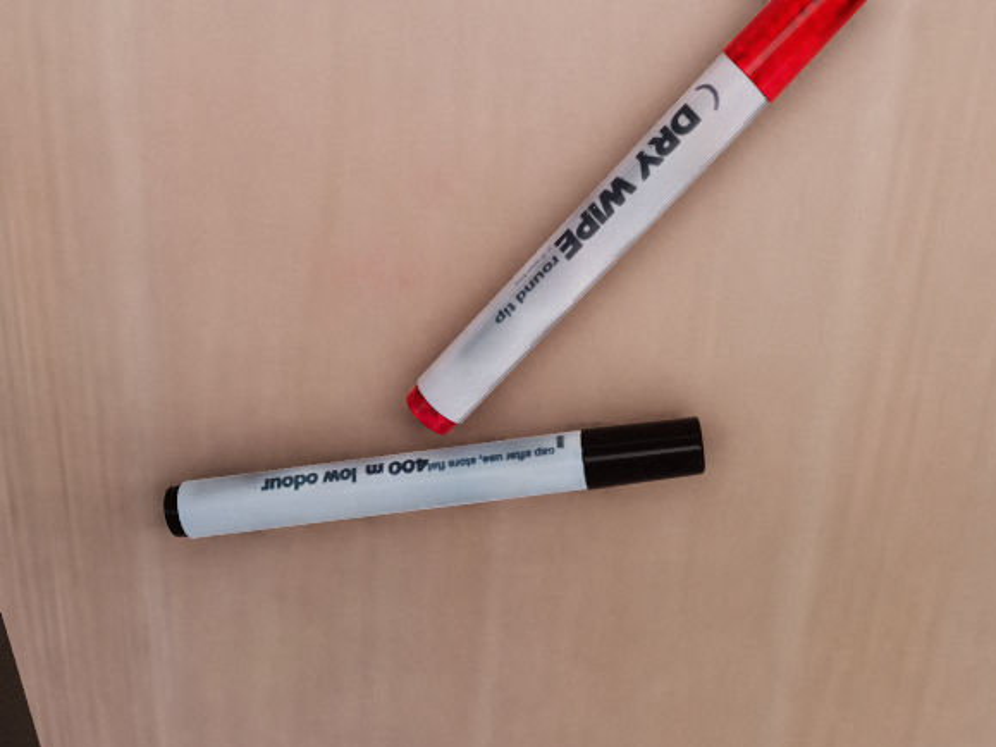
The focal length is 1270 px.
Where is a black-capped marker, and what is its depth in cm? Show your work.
Location: (384, 475)
Edges: (163, 512), (582, 459)
Size in the image = √((582 - 163)² + (512 - 459)²) = 422 px
Physical size ≈ 11.3 cm
Distance from the camera = focal length · physical size / size in the image = 1270 · 11.3 / 422 = 34.0 cm
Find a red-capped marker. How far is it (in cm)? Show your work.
Location: (437, 389)
Edges: (418, 419), (746, 77)
Size in the image = √((746 - 418)² + (419 - 77)²) = 474 px
Physical size ≈ 11.4 cm
Distance from the camera = focal length · physical size / size in the image = 1270 · 11.4 / 474 = 30.5 cm
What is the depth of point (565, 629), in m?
0.37
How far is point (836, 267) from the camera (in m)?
0.33
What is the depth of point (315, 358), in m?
0.34
